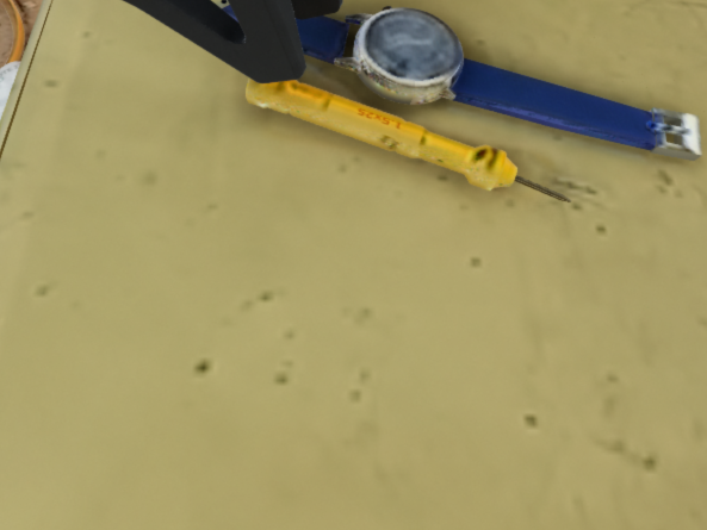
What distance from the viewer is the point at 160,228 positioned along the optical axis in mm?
134

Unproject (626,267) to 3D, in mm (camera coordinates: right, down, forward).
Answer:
(74, 0, 147)

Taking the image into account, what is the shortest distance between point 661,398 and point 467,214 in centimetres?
6.4

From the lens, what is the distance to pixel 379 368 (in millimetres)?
129

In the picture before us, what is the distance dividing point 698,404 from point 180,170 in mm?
145

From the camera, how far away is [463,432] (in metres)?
0.127

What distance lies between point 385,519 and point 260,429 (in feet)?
0.107

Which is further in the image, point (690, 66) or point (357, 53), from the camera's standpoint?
point (690, 66)

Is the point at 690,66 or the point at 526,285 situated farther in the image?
the point at 690,66

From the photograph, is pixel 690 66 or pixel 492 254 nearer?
pixel 492 254

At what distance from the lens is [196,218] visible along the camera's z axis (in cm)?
13.6

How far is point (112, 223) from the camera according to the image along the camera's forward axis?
133mm

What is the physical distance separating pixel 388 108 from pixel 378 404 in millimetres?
85

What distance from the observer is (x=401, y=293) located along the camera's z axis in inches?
5.37

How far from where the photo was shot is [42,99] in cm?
14.2

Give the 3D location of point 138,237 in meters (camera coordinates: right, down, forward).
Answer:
(-0.056, -0.007, 0.133)

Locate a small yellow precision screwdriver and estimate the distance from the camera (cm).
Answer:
(398, 138), 14.2 cm

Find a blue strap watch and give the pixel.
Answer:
(396,73)

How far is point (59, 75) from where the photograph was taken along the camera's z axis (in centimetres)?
14.6
